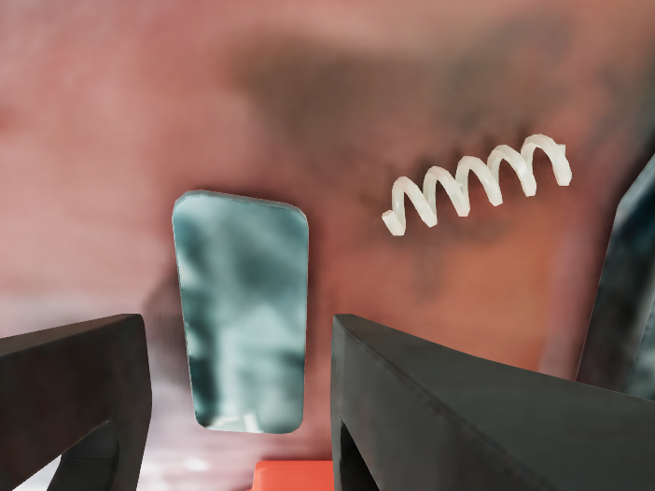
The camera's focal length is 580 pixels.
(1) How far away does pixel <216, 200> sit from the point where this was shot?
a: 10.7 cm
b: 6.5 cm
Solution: b: 6.5 cm
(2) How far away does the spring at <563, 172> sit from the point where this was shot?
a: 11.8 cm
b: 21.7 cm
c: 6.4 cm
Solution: c: 6.4 cm
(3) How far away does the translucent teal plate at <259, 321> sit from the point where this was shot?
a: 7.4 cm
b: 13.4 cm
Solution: a: 7.4 cm
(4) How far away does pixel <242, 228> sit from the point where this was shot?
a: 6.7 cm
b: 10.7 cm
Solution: a: 6.7 cm
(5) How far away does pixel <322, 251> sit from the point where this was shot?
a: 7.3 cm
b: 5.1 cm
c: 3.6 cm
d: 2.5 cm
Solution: a: 7.3 cm
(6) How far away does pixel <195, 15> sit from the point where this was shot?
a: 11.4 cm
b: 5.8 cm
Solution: b: 5.8 cm
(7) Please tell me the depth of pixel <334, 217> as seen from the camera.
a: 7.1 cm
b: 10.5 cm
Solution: a: 7.1 cm
